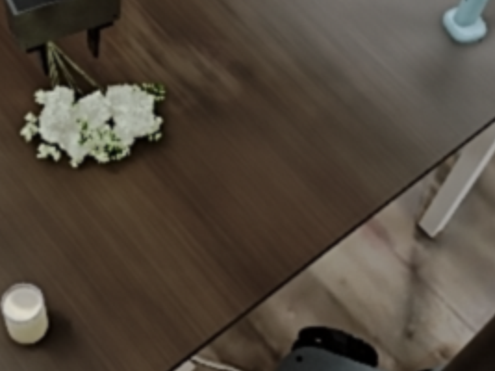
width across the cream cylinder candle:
5cm.
